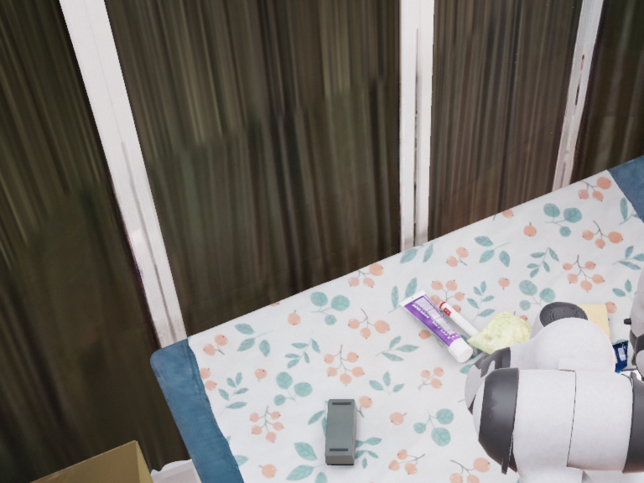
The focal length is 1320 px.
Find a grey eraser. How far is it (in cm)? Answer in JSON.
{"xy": [345, 437], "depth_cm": 221.2}
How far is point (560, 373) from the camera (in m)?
1.502
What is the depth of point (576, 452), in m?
1.467
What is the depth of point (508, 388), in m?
1.484
